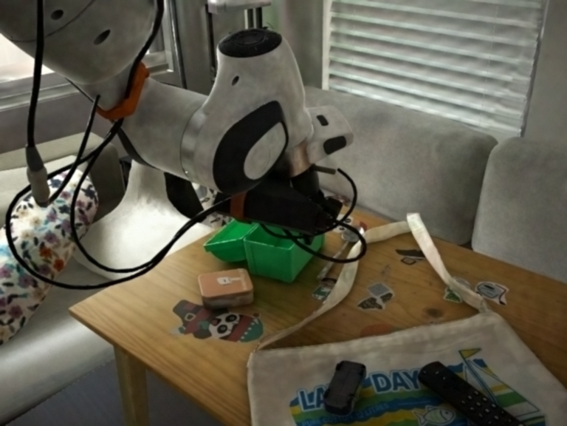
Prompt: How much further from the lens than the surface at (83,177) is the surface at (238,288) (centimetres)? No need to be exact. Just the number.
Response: 15

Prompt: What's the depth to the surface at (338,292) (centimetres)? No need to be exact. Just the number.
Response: 83

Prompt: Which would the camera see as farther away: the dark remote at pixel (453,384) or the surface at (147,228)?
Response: surface at (147,228)

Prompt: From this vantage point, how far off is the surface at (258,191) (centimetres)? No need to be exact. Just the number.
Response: 72

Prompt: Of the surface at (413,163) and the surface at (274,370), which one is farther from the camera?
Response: surface at (413,163)

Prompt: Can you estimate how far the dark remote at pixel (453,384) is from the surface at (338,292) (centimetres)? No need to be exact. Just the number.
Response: 22

